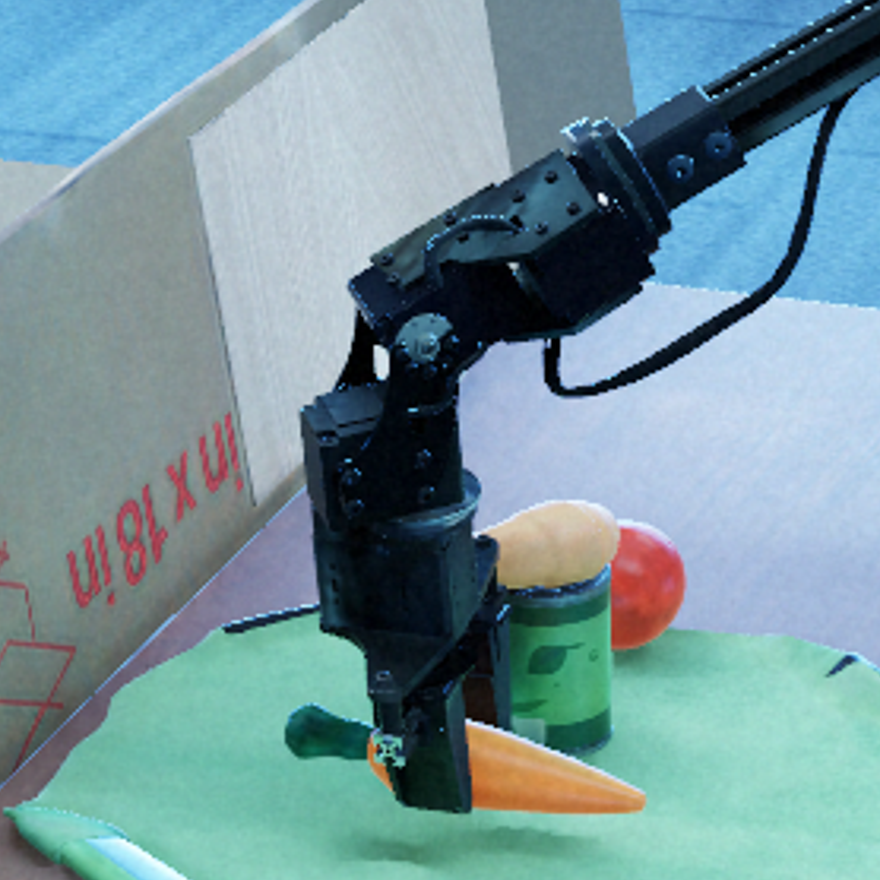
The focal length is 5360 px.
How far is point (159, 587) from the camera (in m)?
1.93
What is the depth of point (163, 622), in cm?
193.0
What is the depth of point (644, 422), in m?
2.11
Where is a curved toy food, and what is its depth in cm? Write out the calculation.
Pixel: (584, 552)
Edges: (538, 505), (564, 584)
Apparent span = √((564 − 538)² + (584 − 505)²) = 83 px
Physical span ≈ 2.9 cm
Depth = focal length × physical span ÷ apparent span = 5360 × 2.9 ÷ 83 = 187.3 cm
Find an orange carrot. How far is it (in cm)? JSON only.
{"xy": [542, 770], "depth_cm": 173.0}
